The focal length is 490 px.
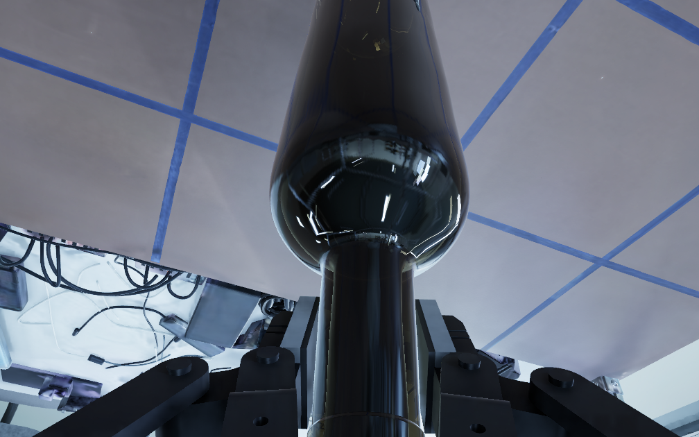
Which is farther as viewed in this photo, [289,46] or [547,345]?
[547,345]

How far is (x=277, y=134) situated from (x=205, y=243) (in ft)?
0.623

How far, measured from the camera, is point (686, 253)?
550 millimetres

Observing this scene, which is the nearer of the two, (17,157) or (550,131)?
(550,131)

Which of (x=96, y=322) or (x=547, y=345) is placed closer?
(x=547, y=345)

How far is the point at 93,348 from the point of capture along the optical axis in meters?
0.951

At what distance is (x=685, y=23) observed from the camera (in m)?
0.361

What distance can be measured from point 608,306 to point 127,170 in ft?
1.969

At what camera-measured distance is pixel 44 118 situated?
1.468 ft

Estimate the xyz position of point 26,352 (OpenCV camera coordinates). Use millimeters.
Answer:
(-648, 269, 975)

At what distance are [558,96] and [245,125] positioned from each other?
273 millimetres

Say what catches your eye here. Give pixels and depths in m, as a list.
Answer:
- black wine bottle (349, 157): 0.145 m

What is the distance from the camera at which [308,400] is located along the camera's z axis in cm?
12.4

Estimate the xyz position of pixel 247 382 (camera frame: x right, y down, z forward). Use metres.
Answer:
(-0.021, 0.034, 0.100)

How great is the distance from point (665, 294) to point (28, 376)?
1.195 meters

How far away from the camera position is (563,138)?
1.448ft

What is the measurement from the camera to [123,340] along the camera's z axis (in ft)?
3.023

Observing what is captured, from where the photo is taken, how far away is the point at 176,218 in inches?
21.29
